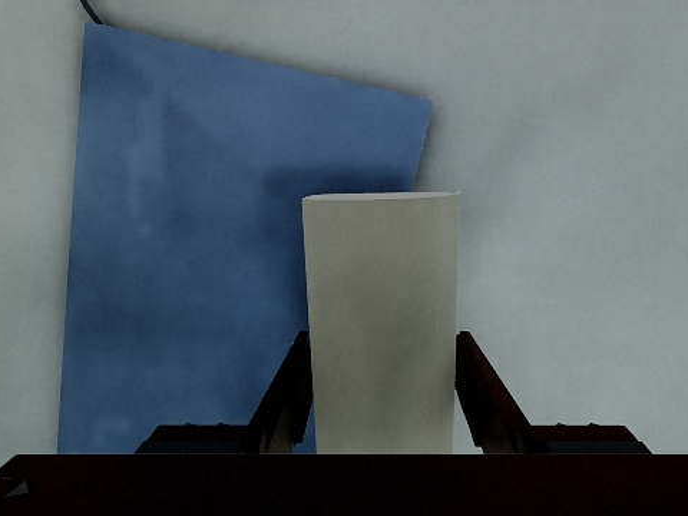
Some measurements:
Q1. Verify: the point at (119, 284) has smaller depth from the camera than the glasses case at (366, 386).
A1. no

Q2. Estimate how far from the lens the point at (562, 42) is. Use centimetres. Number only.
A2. 18.2

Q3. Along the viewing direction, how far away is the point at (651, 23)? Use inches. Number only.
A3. 7.0

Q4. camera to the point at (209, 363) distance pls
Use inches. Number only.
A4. 8.7

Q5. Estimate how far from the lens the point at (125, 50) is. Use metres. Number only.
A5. 0.191

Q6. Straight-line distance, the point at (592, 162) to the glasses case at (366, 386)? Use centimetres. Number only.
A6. 13.9

